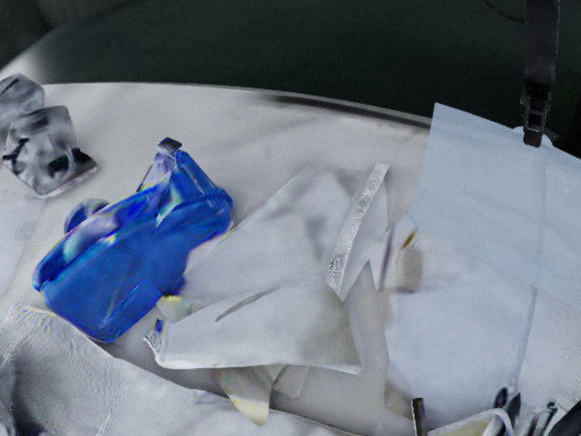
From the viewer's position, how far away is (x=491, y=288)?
250mm

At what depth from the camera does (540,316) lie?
8.49 inches

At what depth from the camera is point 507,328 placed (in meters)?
0.226

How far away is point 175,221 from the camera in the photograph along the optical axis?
307 millimetres

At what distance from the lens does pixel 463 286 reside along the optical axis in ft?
0.847

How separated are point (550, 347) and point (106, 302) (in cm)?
39.4

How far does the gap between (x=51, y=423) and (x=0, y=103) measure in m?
1.000

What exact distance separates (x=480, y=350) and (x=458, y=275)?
0.070 meters

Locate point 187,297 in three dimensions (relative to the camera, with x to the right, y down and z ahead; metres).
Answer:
(-0.099, 0.077, 0.304)

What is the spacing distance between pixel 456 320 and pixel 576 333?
0.381 feet

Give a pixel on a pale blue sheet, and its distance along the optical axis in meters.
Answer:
(506, 195), 0.274 meters

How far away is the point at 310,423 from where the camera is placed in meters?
0.207

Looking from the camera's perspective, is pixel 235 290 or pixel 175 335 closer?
pixel 175 335

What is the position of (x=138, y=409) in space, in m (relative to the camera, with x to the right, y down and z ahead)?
(-0.110, 0.139, 0.196)

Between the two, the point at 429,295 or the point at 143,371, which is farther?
the point at 429,295

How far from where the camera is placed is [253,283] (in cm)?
30.2

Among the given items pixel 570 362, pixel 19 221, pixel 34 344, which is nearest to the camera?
pixel 570 362

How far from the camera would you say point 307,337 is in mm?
227
